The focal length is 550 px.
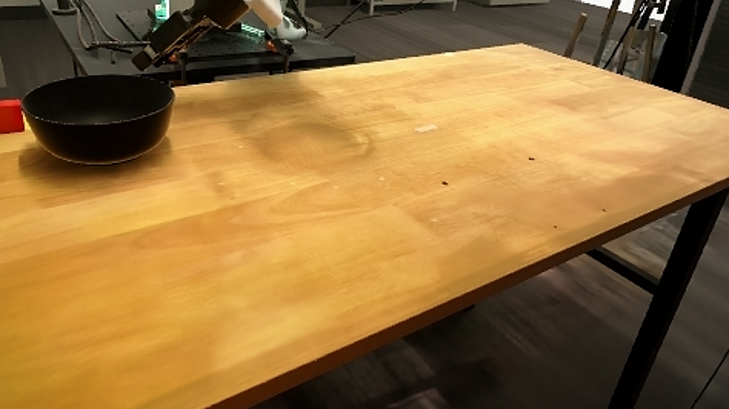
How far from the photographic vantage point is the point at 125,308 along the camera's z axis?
0.434 meters

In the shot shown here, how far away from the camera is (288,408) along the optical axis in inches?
49.41

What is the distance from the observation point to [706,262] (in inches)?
76.79

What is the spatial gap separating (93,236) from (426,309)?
31.7 cm

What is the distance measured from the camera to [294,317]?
448 millimetres

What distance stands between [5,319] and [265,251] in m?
0.215

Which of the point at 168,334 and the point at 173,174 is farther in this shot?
the point at 173,174

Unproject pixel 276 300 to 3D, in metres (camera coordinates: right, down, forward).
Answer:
(-0.075, 0.080, 0.462)

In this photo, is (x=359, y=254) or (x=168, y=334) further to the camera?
(x=359, y=254)

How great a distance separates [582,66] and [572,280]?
810 millimetres

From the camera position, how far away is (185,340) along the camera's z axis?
0.414m

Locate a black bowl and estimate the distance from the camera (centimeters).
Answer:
(83, 106), 69.2 centimeters

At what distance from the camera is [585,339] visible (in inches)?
61.37

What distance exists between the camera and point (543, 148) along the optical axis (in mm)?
793

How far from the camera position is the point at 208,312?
441 millimetres

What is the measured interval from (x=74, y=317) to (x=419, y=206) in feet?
1.173

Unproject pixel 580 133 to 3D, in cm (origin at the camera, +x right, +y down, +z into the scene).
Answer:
(32.8, -11.1, 85.7)

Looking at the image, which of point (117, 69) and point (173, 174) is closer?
point (173, 174)
